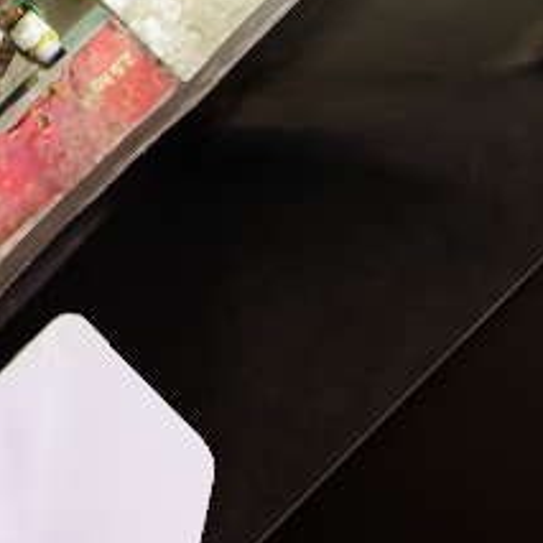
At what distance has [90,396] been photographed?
4.47m

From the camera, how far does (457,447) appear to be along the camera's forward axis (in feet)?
14.98

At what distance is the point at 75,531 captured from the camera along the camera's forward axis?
4451 millimetres

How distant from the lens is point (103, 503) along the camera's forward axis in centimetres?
445.5

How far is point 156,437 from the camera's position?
4464mm

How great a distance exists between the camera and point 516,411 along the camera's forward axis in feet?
15.00
